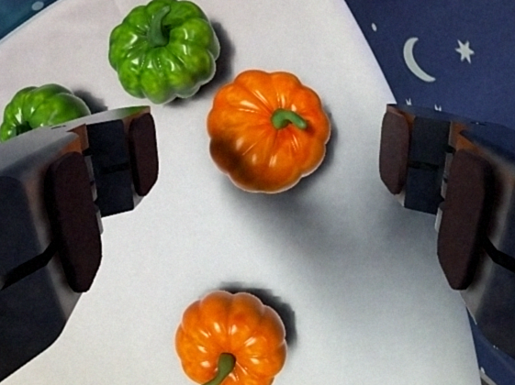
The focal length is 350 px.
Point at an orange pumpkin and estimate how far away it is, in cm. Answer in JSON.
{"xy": [279, 115], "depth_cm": 19.8}
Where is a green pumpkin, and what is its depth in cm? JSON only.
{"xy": [152, 63], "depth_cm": 20.5}
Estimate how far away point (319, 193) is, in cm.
26.2
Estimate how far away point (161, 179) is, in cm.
26.0
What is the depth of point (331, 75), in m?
0.258
